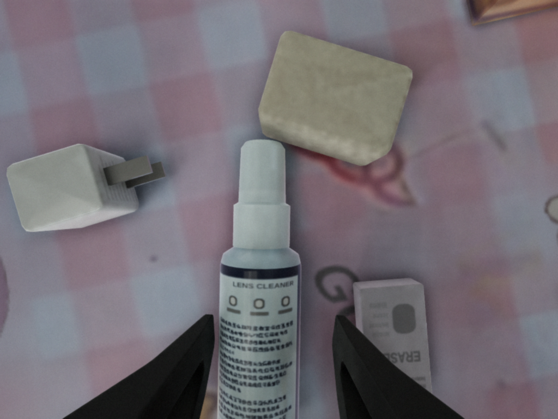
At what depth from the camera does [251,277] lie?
9.5 centimetres

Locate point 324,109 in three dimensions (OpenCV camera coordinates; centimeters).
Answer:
(1.5, -3.3, 9.8)

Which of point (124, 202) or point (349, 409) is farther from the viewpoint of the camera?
point (124, 202)

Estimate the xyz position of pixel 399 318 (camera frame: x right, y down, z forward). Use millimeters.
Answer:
(47, 42, 114)

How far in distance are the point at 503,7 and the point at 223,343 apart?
0.546ft

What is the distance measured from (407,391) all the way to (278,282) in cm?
4.7

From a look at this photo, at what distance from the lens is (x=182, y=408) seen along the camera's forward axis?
8.8cm

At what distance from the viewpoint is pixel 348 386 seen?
9.0 centimetres

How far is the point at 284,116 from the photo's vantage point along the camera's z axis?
0.099 meters

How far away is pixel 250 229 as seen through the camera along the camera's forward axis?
10.0 cm

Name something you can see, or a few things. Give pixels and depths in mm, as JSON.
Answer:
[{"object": "white spray bottle", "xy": [258, 322], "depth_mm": 95}, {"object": "white charger", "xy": [88, 198], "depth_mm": 98}, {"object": "cream block", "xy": [331, 107], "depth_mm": 98}]

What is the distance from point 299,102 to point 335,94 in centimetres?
1.2

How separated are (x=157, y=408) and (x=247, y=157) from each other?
0.074 m

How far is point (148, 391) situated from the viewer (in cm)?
6.1

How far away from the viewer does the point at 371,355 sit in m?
0.075

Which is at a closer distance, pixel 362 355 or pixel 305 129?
pixel 362 355

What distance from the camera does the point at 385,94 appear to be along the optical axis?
0.324 feet
